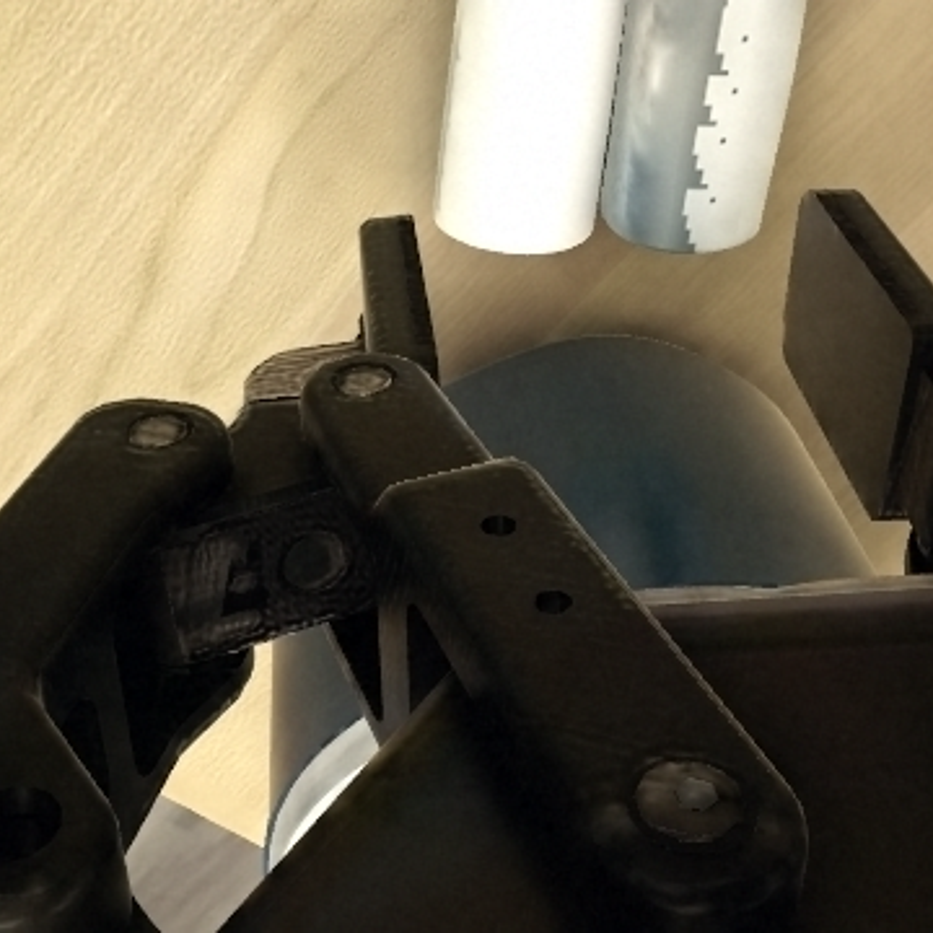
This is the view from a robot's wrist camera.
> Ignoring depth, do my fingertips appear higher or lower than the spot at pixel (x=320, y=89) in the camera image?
In the camera image, the fingertips appear lower than the spot at pixel (x=320, y=89).
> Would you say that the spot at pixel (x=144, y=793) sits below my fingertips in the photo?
Yes.
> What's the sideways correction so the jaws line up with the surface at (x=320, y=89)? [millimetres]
Roughly 32 mm left.
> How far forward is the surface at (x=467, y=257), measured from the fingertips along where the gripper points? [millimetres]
125 mm or so.
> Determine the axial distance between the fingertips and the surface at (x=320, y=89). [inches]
Still 4.9 in.
